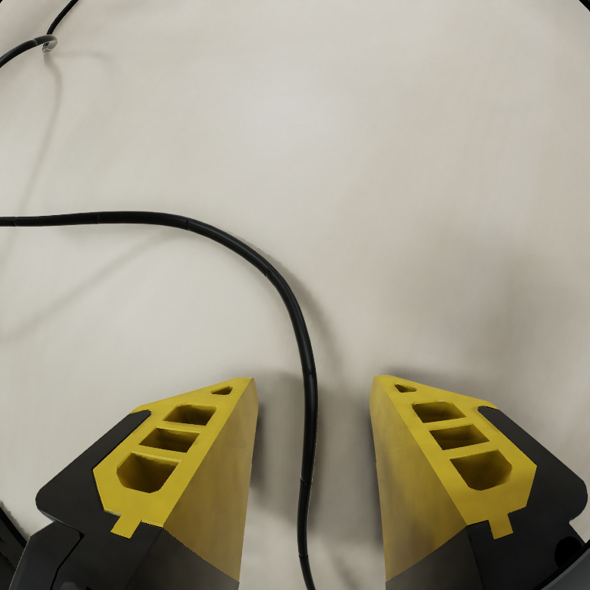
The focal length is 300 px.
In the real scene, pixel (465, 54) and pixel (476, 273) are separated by 0.12 metres, point to point.
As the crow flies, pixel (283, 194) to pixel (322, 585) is 0.18 metres.
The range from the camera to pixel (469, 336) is 0.10 metres.
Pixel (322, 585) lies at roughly 0.10 metres from the camera.
